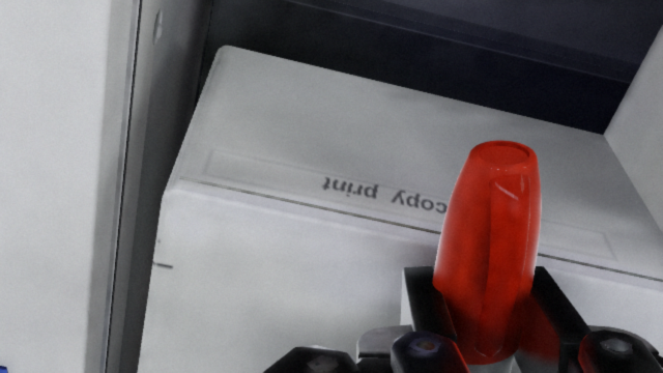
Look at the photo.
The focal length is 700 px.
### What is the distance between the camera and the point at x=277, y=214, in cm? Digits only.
16.8

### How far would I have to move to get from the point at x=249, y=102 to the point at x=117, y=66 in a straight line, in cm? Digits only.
4.3

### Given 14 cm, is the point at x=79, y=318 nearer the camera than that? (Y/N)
N

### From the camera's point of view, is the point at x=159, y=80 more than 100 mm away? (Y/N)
Y

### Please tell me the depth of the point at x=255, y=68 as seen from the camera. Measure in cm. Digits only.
22.6

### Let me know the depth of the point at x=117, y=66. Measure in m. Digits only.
0.177

